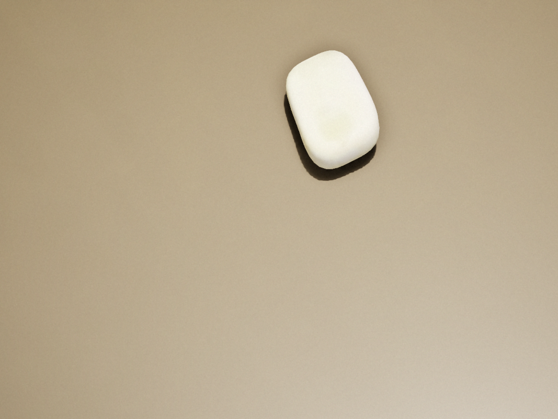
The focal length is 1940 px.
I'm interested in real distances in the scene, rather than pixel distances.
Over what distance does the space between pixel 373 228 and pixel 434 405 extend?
44 millimetres

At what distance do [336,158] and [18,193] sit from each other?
7.3 cm

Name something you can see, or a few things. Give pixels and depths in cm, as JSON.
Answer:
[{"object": "white sweet", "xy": [329, 87], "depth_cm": 43.7}]

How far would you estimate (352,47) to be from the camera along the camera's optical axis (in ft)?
1.490

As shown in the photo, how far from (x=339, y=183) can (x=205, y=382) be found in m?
0.056

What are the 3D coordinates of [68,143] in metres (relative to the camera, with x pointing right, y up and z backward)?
(-0.049, 0.015, -0.447)

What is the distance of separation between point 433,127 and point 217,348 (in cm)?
7.2

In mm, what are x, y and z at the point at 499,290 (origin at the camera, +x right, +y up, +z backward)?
(49, -18, -428)

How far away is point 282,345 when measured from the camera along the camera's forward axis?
42.5cm

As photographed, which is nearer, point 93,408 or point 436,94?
point 93,408

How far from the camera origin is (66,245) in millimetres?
437

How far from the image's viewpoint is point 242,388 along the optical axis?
1.383 ft

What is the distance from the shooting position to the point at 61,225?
1.440 ft

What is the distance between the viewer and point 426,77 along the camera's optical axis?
0.450m

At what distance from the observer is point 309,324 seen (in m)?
0.427

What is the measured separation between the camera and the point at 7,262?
436 millimetres
